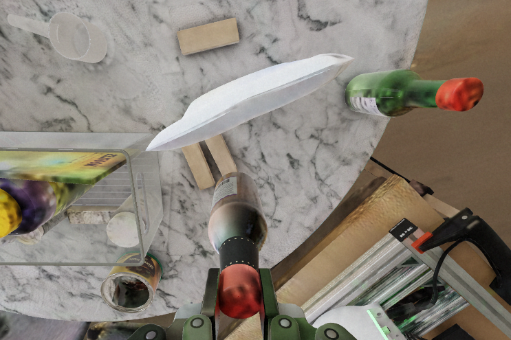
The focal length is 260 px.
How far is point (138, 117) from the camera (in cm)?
37.5
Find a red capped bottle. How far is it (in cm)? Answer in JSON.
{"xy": [237, 235], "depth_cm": 17.9}
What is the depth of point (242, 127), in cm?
38.4
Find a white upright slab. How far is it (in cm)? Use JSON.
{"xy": [247, 96], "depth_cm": 14.8}
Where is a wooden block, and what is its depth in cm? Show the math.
Position in the image: (212, 36)
Edge pixels: (179, 43), (237, 29)
Size in the image = √((237 - 179)² + (43 - 29)²) = 60 px
True size ≈ 7.5 cm
Depth = focal length × true size / size in the image = 260 × 7.5 / 60 = 32.5 cm
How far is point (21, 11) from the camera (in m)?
0.32
